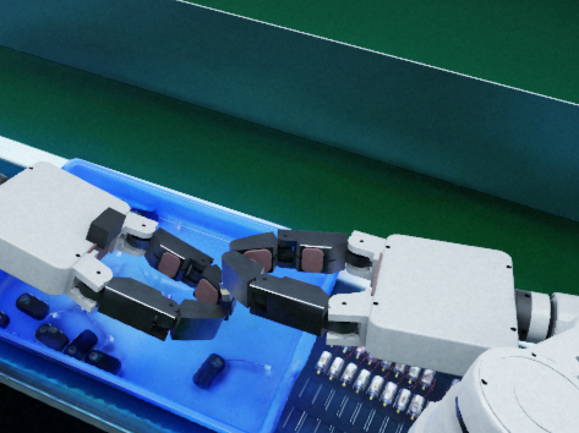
Need depth of the spot at pixel [31, 372] from the camera. (Unit: inches) Roughly 31.2in.
Tell me by how much the spot at pixel [153, 105] is farther from the camera than the spot at pixel [489, 302]. (Unit: inches) Roughly 21.0in.
Estimate the true distance between the spot at pixel [383, 107] and the spot at pixel [321, 264]. (Unit: inches) Roughly 22.0in.
So how far away from us is the spot at pixel [350, 322] in this picture, in inches? Roughly 23.5in.
Work out whether the spot at pixel [321, 264] or the spot at pixel [383, 107] is the more distant one. The spot at pixel [383, 107].
Tell me the distance from the viewpoint to the spot at pixel [273, 431]. (Unit: inches) Roughly 28.2in.
